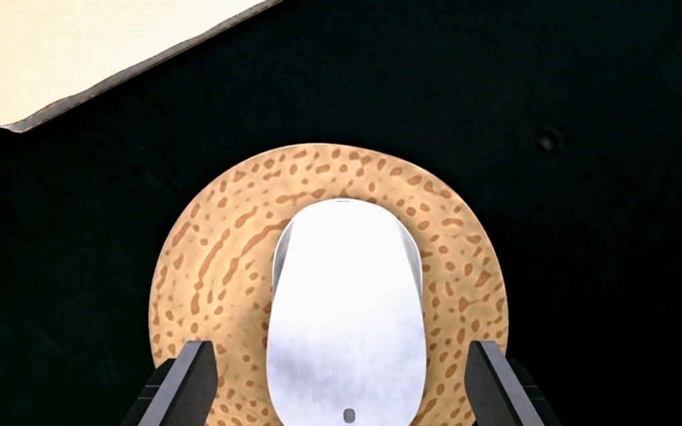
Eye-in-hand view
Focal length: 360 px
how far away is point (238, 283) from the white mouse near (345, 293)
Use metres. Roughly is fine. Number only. 0.06
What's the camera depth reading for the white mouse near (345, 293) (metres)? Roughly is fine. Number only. 0.12
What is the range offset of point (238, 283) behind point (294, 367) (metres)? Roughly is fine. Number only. 0.03
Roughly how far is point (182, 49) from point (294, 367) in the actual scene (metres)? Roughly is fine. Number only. 0.14
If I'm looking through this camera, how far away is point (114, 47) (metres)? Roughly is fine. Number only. 0.15
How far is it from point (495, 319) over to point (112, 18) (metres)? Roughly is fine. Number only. 0.20
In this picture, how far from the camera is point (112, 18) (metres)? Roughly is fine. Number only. 0.15
